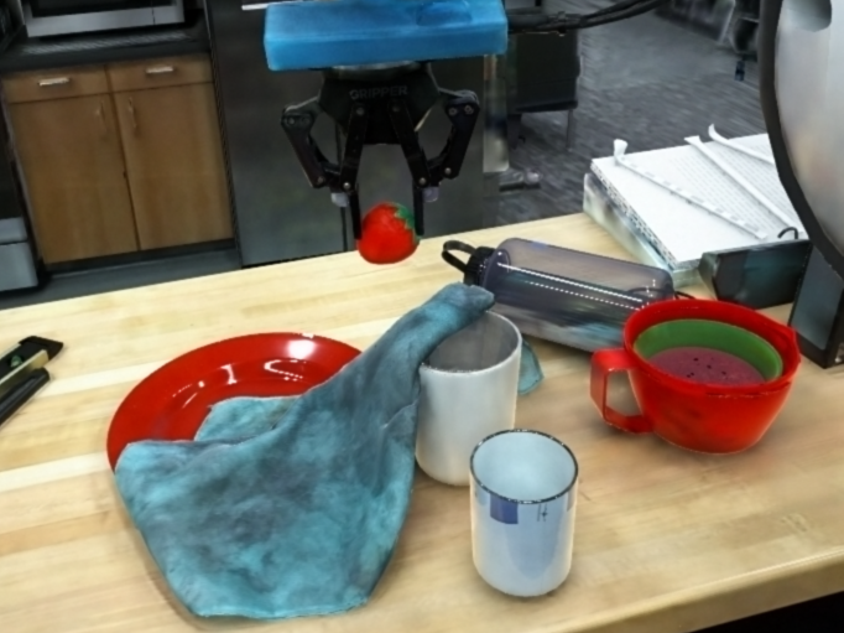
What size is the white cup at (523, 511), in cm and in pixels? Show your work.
True span: about 11.1 cm
Edge pixels: (523, 430), (523, 595)
Span in the image = 595 - 430 = 165 px
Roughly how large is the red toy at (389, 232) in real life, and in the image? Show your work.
True span: about 4.5 cm
Edge pixels: (356, 243), (414, 224)
Span in the image = sqrt((414 - 356)^2 + (243 - 224)^2) = 61 px
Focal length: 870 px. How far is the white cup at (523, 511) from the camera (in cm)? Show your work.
Distance from the camera = focal length * true span / span in the image = 870 * 11.1 / 165 = 58.5 cm
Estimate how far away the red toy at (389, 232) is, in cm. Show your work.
Distance from the camera = focal length * true span / span in the image = 870 * 4.5 / 61 = 64.2 cm
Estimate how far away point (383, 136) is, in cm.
59.8
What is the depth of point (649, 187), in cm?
106.7
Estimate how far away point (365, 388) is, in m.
0.703
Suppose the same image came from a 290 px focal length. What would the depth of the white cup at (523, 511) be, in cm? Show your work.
Distance from the camera = focal length * true span / span in the image = 290 * 11.1 / 165 = 19.5 cm
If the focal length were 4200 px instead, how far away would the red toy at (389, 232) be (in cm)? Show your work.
Distance from the camera = focal length * true span / span in the image = 4200 * 4.5 / 61 = 309.8 cm
